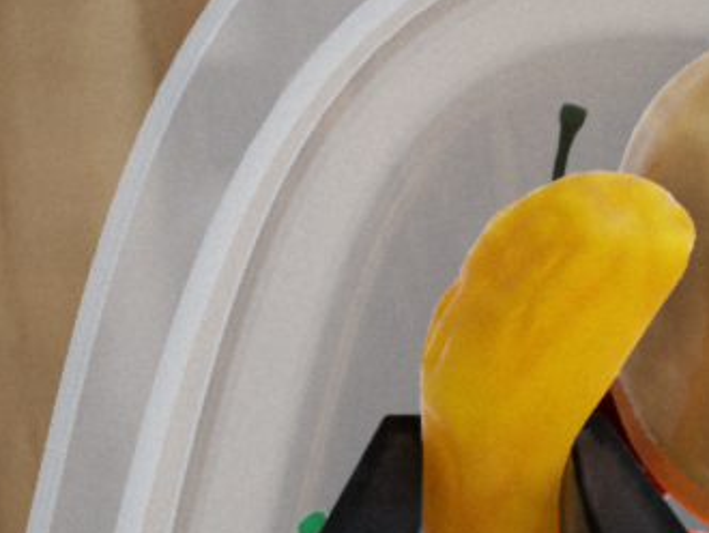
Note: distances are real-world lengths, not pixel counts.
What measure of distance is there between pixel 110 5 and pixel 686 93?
0.251 feet

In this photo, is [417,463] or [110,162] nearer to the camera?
[417,463]

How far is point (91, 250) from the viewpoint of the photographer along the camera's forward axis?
6.42 inches

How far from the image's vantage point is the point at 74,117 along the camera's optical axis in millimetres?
161

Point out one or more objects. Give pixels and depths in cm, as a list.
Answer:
- yellow banana (555, 269): 8.7 cm

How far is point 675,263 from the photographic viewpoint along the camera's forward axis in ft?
0.287

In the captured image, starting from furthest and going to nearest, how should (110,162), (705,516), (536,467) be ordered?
(110,162) → (705,516) → (536,467)

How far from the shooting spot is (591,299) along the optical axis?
3.42 inches

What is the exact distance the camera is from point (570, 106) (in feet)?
0.408

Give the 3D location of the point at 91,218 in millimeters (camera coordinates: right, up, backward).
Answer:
(-35, 7, -162)

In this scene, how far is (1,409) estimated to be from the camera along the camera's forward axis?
0.167 m

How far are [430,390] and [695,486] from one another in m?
0.038

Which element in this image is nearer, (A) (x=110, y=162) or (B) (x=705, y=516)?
(B) (x=705, y=516)

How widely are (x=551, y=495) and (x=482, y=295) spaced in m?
0.023

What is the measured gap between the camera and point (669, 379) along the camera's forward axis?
0.117 m

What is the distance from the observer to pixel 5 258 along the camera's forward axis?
16.4 cm

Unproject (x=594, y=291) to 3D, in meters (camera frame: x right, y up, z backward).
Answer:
(0.017, -0.002, -0.087)
